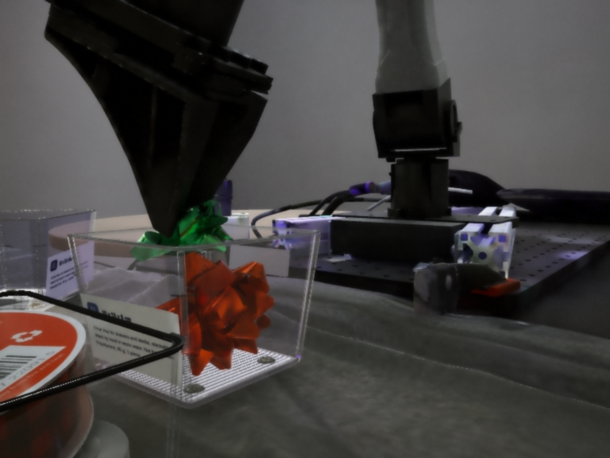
quick check: the surface at column 401, row 349 or the surface at column 573, row 32 closer to cam? the surface at column 401, row 349
Compared to the surface at column 561, row 402, how much farther from the lens is the surface at column 567, row 173? Round it. 166 centimeters
Need the closer of the surface at column 551, row 44 and the surface at column 454, row 230 to the camera. the surface at column 454, row 230
